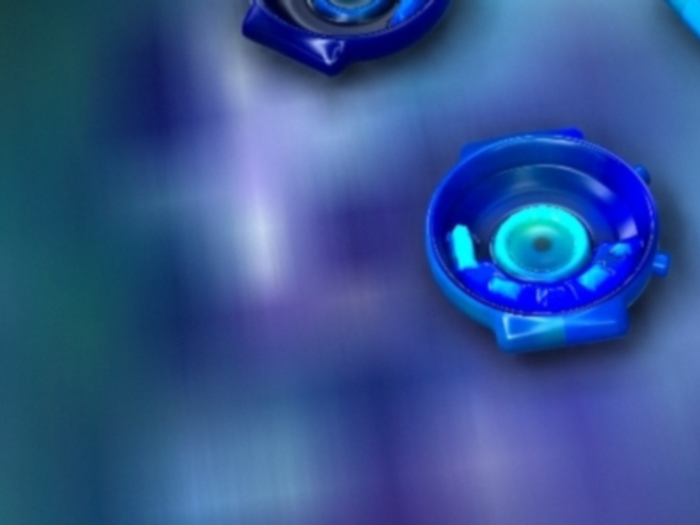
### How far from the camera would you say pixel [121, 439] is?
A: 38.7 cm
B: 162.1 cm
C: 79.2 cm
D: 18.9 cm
A

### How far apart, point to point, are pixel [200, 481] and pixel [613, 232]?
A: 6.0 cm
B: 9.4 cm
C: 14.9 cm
B

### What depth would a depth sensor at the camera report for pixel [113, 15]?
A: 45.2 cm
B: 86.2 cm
A

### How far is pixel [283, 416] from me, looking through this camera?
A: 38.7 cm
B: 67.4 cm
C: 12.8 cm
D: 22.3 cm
A

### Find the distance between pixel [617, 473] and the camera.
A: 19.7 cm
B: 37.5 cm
B

